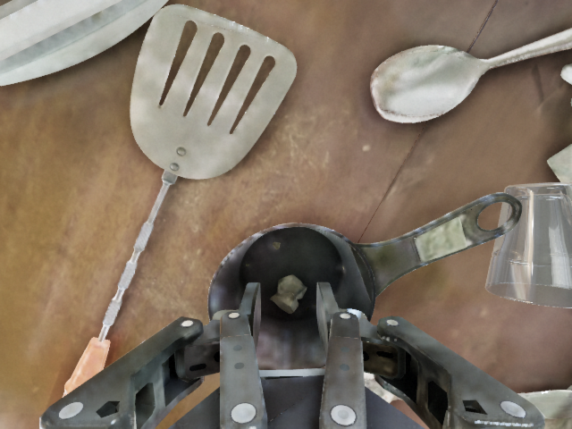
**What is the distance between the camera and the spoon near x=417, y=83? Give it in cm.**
Roughly 18.0 centimetres.

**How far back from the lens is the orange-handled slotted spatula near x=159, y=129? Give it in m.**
I'd say 0.173 metres.

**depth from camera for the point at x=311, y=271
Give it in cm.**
Somewhere near 20.2 centimetres.

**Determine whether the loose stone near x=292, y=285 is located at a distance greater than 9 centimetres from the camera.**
Yes

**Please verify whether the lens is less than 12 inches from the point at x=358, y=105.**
Yes

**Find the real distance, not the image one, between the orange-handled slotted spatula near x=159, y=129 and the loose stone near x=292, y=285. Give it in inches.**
About 4.6 inches, straight-line.

